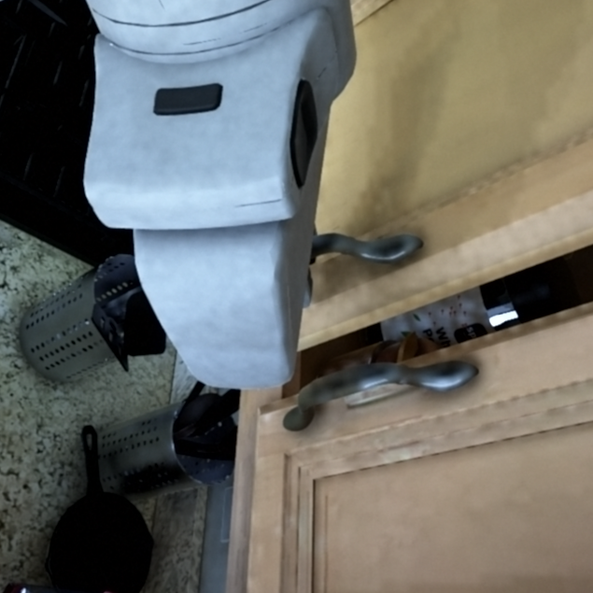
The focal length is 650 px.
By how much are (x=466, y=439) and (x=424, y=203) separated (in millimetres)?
125

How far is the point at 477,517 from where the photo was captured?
29.9 centimetres

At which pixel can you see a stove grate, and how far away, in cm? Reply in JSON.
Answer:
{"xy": [82, 54], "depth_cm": 106.6}

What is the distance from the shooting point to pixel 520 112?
0.34 meters

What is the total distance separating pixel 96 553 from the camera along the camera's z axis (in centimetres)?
84.7

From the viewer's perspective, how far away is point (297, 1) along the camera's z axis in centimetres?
19.8

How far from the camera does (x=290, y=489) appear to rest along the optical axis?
0.37 metres

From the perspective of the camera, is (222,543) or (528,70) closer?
(528,70)

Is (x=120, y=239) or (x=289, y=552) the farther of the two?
(x=120, y=239)

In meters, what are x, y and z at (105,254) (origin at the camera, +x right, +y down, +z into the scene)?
(-0.296, -0.065, 1.009)

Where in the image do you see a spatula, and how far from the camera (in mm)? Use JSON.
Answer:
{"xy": [111, 325], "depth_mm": 719}

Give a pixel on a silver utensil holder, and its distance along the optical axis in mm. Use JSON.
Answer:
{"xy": [78, 305], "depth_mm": 782}

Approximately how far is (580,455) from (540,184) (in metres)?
0.12

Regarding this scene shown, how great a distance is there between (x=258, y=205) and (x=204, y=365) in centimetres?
7.4

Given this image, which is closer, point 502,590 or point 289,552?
point 502,590

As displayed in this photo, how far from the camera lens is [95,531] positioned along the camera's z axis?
0.86 metres

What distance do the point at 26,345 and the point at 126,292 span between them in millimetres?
145

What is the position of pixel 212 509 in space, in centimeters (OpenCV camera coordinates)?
(-11.5, 29.0, 88.9)

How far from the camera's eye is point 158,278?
0.21m

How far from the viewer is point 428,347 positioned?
46.6 cm
